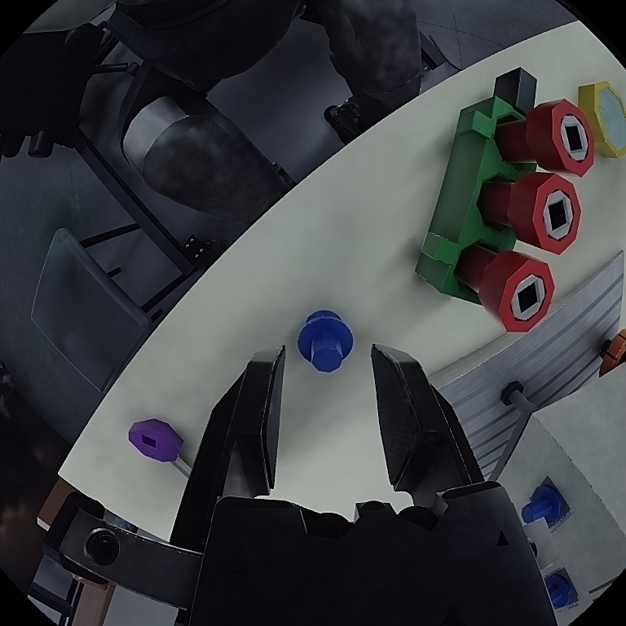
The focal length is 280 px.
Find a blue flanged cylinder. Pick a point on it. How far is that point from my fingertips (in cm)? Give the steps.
Where the fingertips would meet: pixel (325, 351), depth ≈ 10.6 cm
Blue flanged cylinder: pixel (327, 351), depth ≈ 10.1 cm
Ahead = object depth - fingertip depth = 10.1 - 10.6 = -0.5 cm
Right of the fingertips ≈ 0.0 cm
Down from the fingertips ≈ 0.0 cm
Distance = √(ahead² + right² + down²) = √((-0.5)² + 0.0² + 0.0²) = 0.5 cm
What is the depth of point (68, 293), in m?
0.46
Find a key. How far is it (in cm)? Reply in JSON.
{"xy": [146, 438], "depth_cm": 16.0}
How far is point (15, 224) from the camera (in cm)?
74.9
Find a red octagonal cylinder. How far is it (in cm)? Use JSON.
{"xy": [509, 298], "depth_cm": 6.3}
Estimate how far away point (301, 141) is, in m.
0.73
